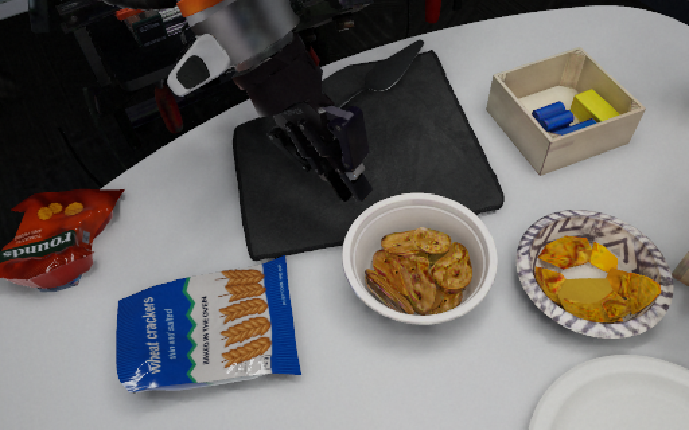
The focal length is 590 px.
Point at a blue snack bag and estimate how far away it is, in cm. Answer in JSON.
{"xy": [225, 329], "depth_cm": 59.1}
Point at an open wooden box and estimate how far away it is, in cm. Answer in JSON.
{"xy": [533, 77], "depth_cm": 77.8}
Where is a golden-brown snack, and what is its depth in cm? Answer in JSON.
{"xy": [463, 280], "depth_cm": 59.8}
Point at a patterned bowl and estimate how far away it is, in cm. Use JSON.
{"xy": [647, 258], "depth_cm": 61.2}
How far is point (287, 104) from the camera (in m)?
0.53
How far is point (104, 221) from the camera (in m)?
0.70
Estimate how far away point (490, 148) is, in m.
0.76
